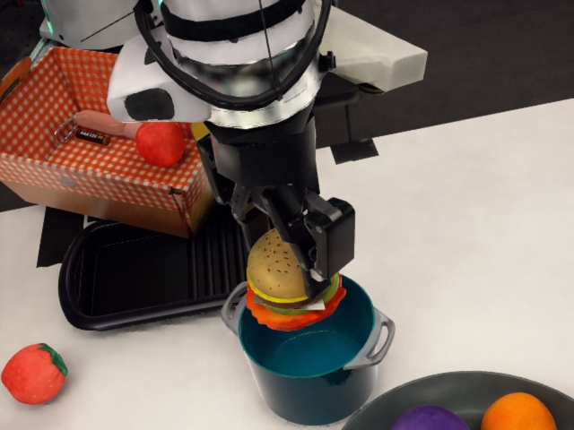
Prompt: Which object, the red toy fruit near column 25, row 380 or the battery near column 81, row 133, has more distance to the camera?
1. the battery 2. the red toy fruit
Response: 1. the battery

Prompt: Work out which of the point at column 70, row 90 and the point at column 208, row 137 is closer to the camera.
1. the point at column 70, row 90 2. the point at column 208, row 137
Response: 2. the point at column 208, row 137

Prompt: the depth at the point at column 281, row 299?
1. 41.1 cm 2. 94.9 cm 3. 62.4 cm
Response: 3. 62.4 cm

